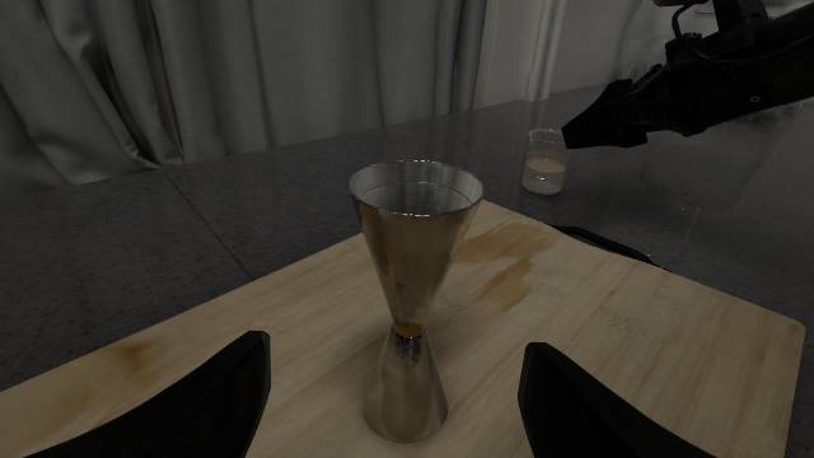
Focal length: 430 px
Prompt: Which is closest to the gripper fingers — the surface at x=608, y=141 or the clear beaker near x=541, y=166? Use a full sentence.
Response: The fingertips lie closer to one of the surface at x=608, y=141 and the clear beaker near x=541, y=166: the surface at x=608, y=141.

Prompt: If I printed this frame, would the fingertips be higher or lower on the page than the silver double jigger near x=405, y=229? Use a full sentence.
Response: The fingertips are lower in the frame.

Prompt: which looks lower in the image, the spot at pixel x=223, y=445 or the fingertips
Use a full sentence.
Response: The spot at pixel x=223, y=445 is lower in the image.

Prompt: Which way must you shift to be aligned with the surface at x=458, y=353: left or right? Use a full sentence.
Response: Relative to the end effector, the surface at x=458, y=353 falls on the right.

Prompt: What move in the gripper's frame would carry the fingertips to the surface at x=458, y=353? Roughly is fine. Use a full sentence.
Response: Using the gripper's own axes, the move from the fingertips to the surface at x=458, y=353 is 3 cm to the right, 6 cm down and 9 cm forward.

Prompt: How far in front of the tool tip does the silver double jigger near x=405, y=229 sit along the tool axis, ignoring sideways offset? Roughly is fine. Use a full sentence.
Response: Measured along the approach axis, the fingertips are short of the silver double jigger near x=405, y=229 by 2 cm.

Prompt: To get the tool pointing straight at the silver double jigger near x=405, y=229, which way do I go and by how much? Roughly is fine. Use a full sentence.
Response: Aiming the tool tip at the silver double jigger near x=405, y=229 without moving forward requires 0 cm to the right and 3 cm up.

